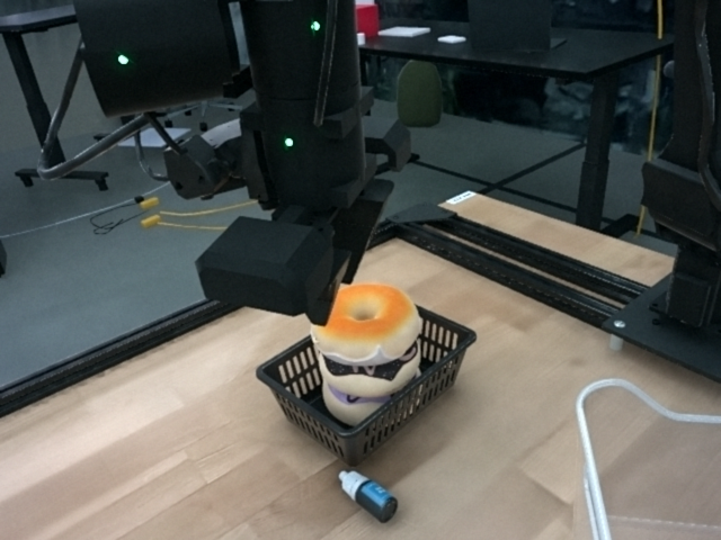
viewer distance to the orange-topped donut at 356,332 (millimetres) ... 420
depth at the blue-labeled food color bottle at 373,500 (millimetres) ... 390
est. distance the blue-labeled food color bottle at 373,500 to the black basket at 325,423 (millimetres) ... 60
the spot at 719,147 depth value (millimetres) ... 402
nearer to lens (the black basket at 325,423 / the spot at 472,276) ... black basket at 325,423
the spot at 608,61 depth value (millimetres) ... 1880
sensor-to-spot at 319,461 distance (millimetres) ... 444
